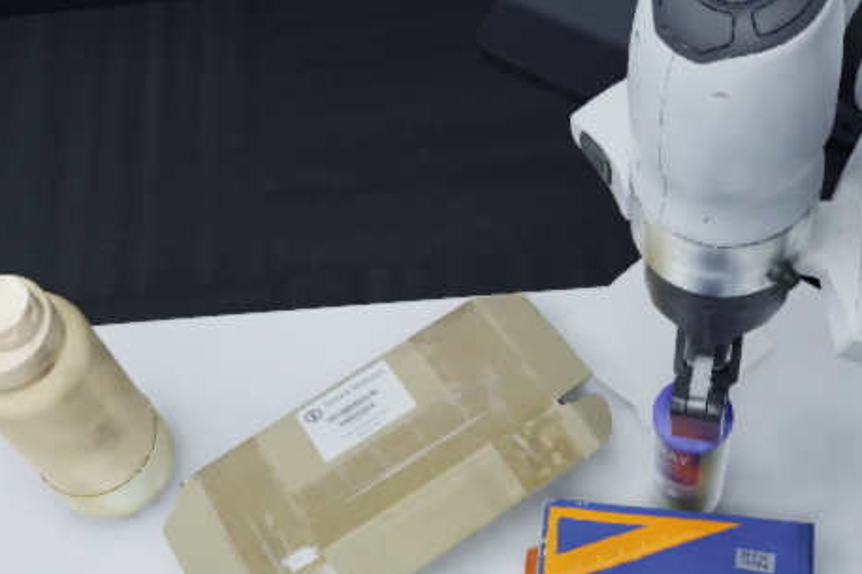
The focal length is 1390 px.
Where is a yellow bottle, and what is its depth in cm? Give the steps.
Location: (79, 422)
Endpoints: (24, 457), (125, 374)
Size in the image = sqrt((125 - 24)^2 + (457 - 374)^2) = 131 px
Real size ≈ 8.6 cm
Distance = focal length * real size / size in the image = 1390 * 8.6 / 131 = 91.3 cm
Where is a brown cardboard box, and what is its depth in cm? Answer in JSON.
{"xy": [418, 443], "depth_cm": 97.4}
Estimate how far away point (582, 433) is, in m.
0.963
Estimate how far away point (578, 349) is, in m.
1.060
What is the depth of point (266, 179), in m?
2.046
